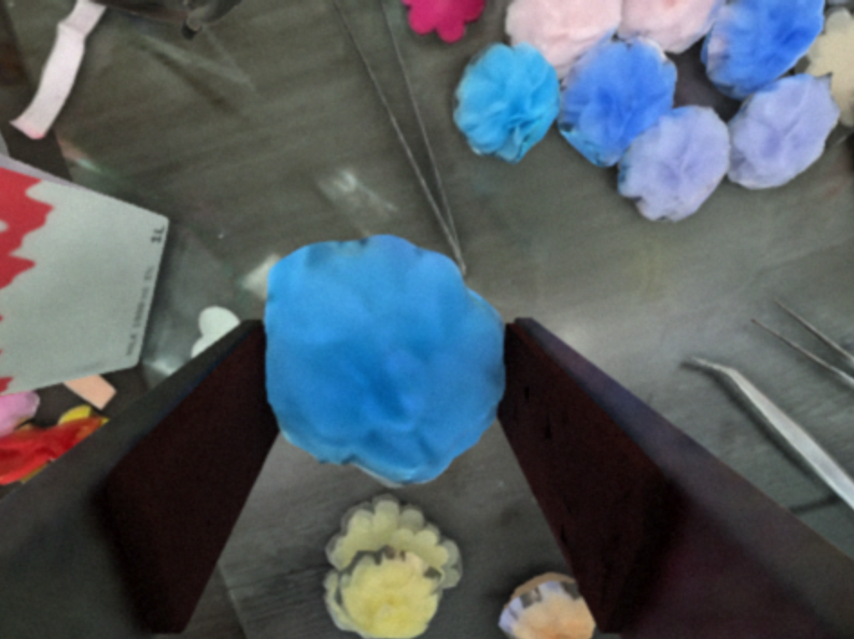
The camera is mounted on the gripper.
end effector aim correction toward the white strip ... left: 6.1 inches; up: 3.7 inches
end effector aim correction toward the lilac fabric flower located at [782, 127] ... right: 7.1 inches; up: 2.5 inches
end effector aim correction toward the pale yellow petal located at [421, 542] ... right: 0.6 inches; down: 5.3 inches
the white strip forward separation from the fingertips along the gripper's axis ... 5.4 inches
the pale yellow petal located at [421, 542] depth (from camera) ... 7.6 inches
the lilac fabric flower located at [782, 127] depth along approach from the fingertips ... 4.8 inches
